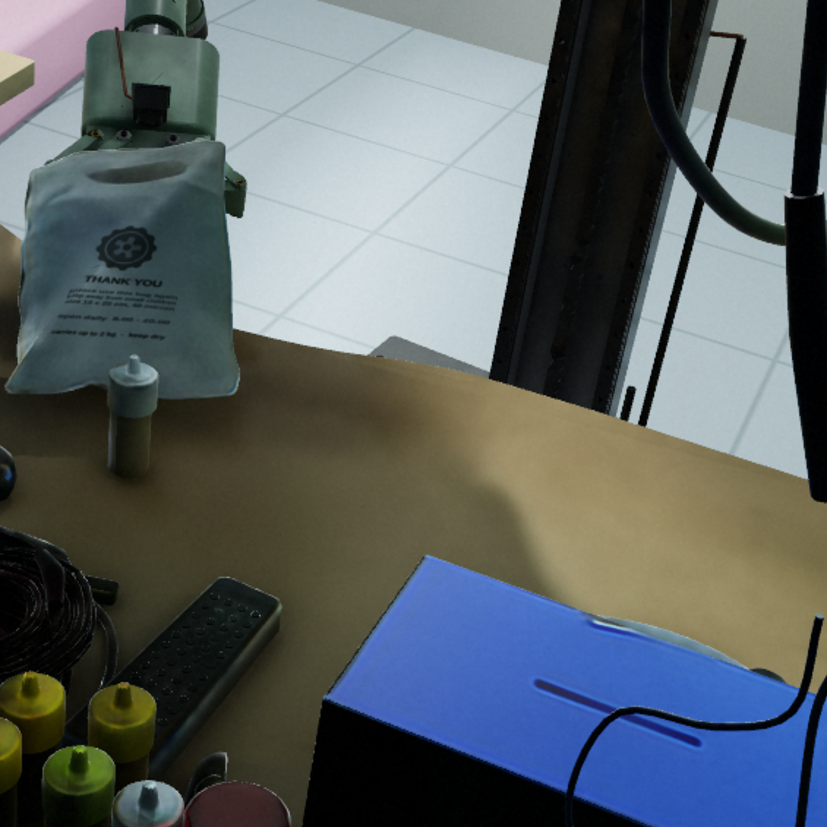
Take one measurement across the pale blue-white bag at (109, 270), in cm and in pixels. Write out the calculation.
Real size ≈ 13.6 cm
Opposite edges: (20, 270), (230, 270)
Size in pixels = 230 - 20 = 210 px
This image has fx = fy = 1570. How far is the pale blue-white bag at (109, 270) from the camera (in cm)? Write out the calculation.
Depth = focal length × real size / size in pixels = 1570 × 13.6 / 210 = 101.7 cm
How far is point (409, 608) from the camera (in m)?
0.586
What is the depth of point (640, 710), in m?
0.398
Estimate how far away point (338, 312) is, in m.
2.751
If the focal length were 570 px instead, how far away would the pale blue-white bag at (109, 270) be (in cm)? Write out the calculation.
Depth = focal length × real size / size in pixels = 570 × 13.6 / 210 = 36.9 cm
